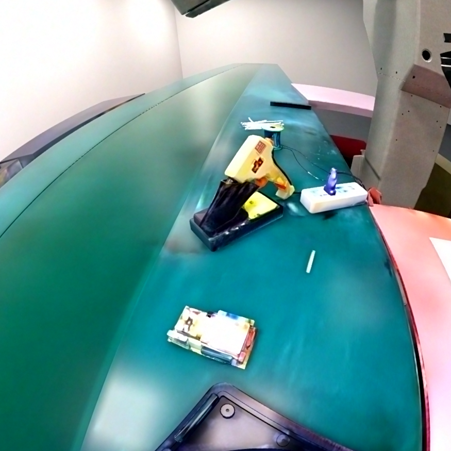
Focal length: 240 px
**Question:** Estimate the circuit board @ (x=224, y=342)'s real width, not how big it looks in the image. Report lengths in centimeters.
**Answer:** 5.1 centimeters

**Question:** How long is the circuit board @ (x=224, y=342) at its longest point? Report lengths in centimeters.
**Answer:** 8.3 centimeters

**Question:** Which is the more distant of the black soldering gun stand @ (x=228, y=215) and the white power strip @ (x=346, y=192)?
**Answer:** The white power strip

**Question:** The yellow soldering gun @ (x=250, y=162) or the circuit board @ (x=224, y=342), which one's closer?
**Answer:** The circuit board

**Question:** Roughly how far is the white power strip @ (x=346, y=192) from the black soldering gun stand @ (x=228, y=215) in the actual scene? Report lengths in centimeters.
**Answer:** 23.4 centimeters

